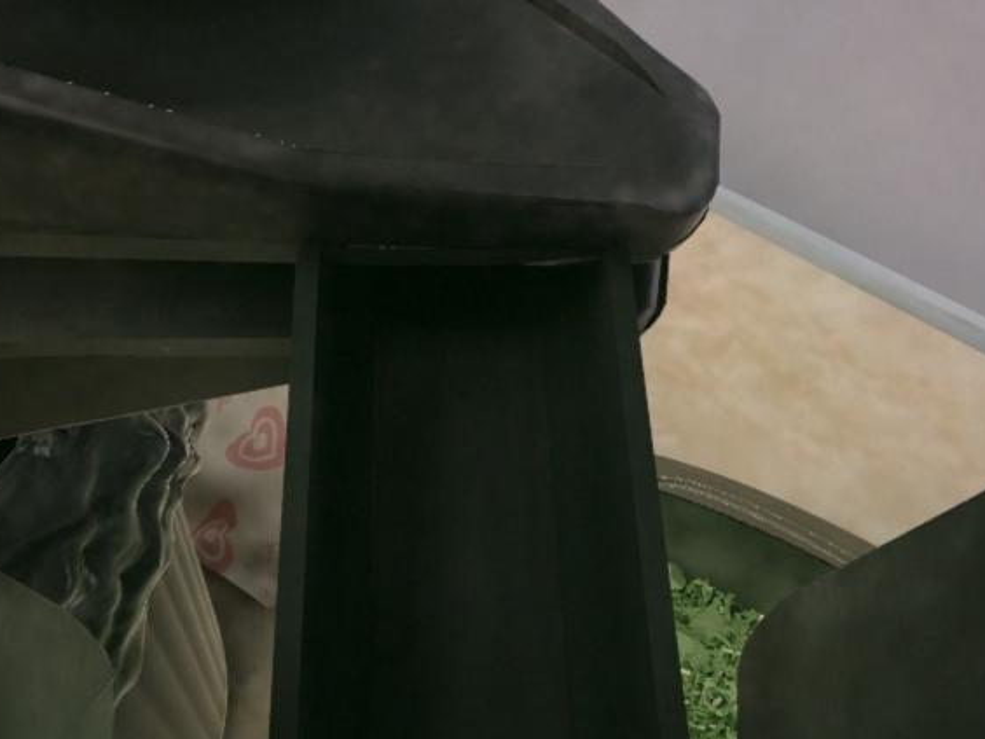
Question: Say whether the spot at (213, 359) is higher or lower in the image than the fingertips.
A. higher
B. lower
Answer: A

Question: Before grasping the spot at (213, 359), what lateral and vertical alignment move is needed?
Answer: Left 0.7in and up 0.6in.

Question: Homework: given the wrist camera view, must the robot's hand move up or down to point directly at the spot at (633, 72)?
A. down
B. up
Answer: B

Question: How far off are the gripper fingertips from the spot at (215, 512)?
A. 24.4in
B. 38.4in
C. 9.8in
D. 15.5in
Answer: D

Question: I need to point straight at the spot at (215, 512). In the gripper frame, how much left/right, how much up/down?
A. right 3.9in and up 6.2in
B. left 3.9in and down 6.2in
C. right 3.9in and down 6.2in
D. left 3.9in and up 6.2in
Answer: B

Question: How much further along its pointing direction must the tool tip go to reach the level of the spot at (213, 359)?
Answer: 0.6in.

